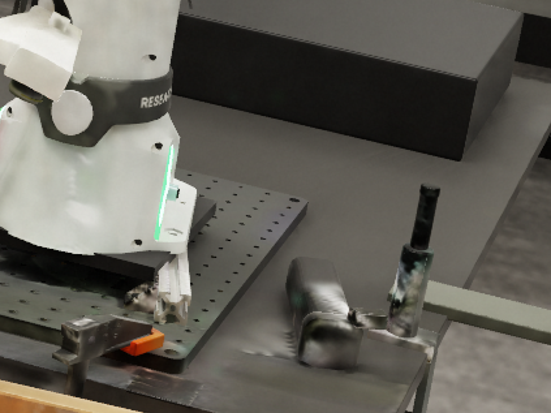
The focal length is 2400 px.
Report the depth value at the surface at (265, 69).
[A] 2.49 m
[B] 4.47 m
A
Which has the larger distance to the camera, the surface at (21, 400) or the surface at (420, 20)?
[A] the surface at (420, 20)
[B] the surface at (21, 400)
A
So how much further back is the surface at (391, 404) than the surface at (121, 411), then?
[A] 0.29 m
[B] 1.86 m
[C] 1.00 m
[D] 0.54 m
A
